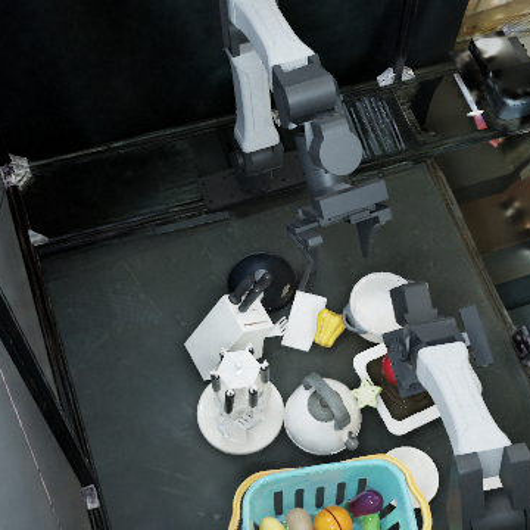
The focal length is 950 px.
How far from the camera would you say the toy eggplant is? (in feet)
4.7 feet
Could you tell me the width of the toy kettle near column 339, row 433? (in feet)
0.4 feet
